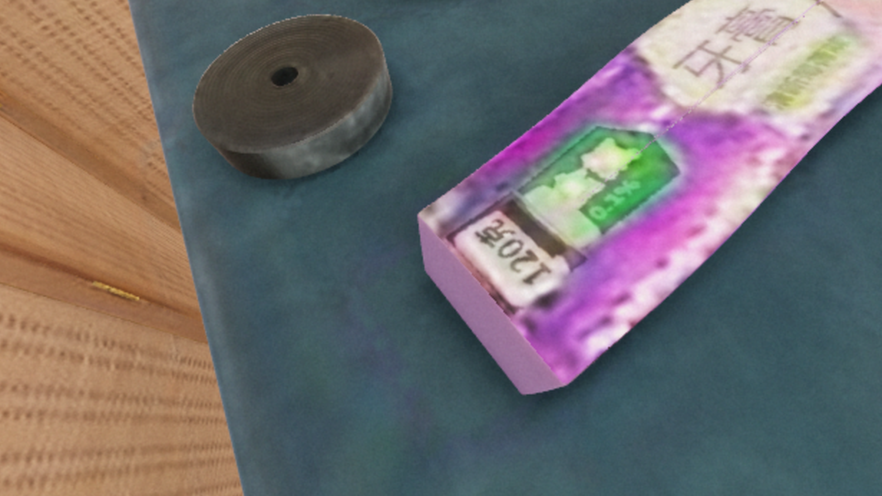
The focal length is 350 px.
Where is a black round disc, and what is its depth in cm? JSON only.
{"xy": [258, 92], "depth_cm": 15.1}
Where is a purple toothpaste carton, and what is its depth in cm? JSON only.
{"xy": [584, 225], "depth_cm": 8.1}
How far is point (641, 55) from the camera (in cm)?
10.2
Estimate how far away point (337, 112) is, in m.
0.139
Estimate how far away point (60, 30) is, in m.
0.589
